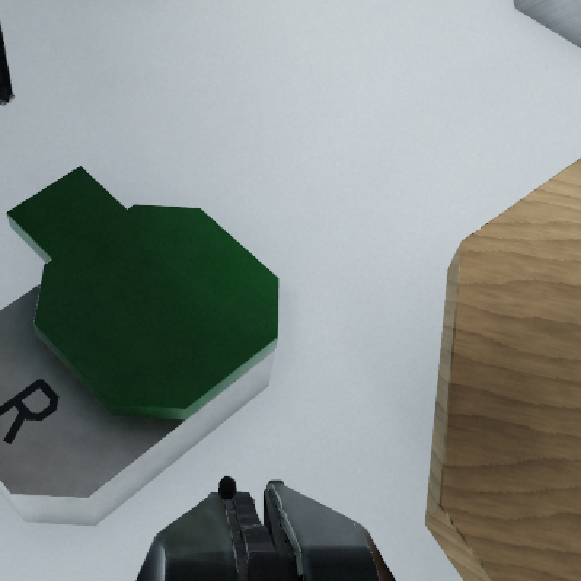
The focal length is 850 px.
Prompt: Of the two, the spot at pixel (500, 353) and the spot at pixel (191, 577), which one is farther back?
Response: the spot at pixel (500, 353)

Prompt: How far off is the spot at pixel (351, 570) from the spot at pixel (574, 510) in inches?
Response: 2.9 inches

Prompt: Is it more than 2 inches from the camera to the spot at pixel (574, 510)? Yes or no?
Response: yes

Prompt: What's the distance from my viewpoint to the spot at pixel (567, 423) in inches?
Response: 5.6 inches

